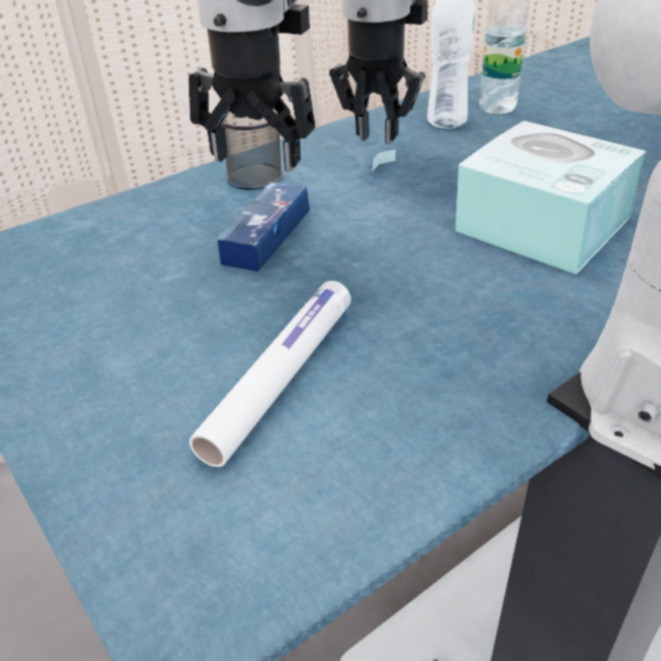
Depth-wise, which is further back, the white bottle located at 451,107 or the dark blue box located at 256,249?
the white bottle
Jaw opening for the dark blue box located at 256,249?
approximately 2.5 inches
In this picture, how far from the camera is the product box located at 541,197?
approximately 31.6 inches
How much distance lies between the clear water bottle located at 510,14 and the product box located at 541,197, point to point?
approximately 17.9 inches
